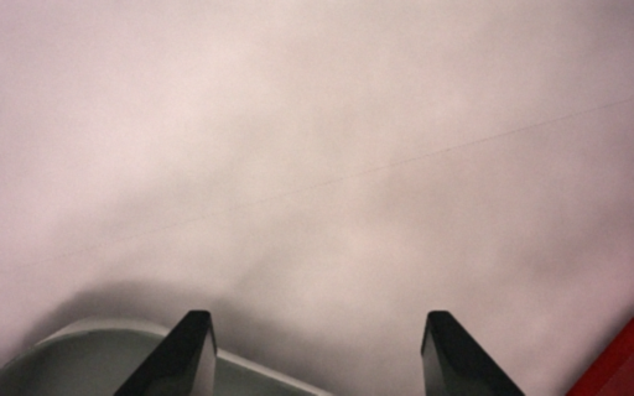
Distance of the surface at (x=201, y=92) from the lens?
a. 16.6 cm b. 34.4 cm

a. 16.6 cm

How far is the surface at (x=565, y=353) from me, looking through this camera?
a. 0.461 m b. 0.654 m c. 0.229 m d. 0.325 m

c. 0.229 m

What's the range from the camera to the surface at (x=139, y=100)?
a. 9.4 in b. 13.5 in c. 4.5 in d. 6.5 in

d. 6.5 in

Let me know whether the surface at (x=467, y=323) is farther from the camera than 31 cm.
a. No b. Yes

a. No

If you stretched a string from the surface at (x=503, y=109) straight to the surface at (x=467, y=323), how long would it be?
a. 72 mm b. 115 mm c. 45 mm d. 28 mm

a. 72 mm

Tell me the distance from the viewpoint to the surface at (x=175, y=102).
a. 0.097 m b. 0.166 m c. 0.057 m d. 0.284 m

b. 0.166 m

